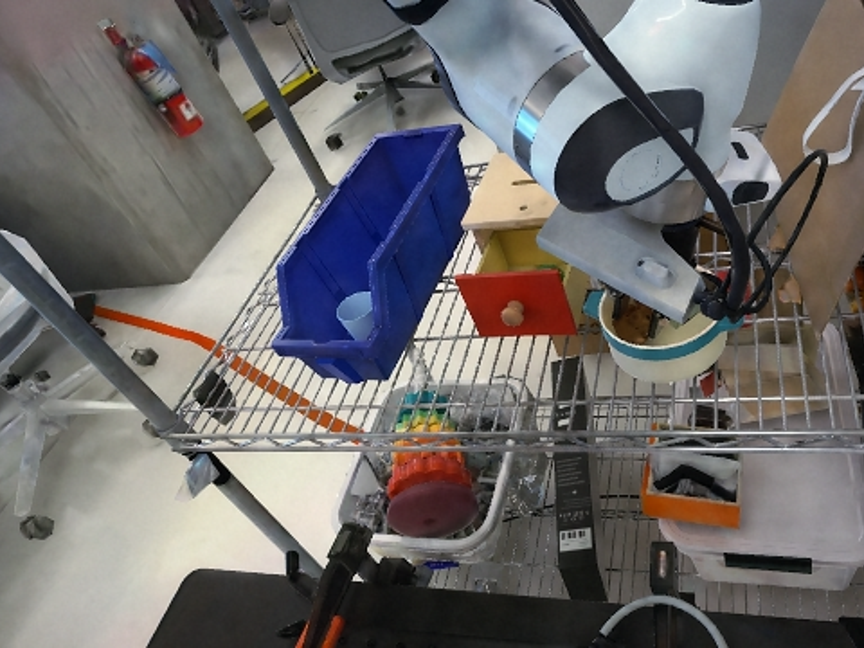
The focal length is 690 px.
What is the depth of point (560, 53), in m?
0.435
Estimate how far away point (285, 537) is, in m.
1.025
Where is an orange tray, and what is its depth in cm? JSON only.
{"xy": [724, 513], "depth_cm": 98.1}
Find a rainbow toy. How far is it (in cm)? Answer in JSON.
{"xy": [407, 510], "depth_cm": 111.7}
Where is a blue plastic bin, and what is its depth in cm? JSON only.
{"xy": [413, 236], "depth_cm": 83.0}
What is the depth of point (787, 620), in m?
0.470
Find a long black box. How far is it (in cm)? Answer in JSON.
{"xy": [575, 479], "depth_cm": 120.0}
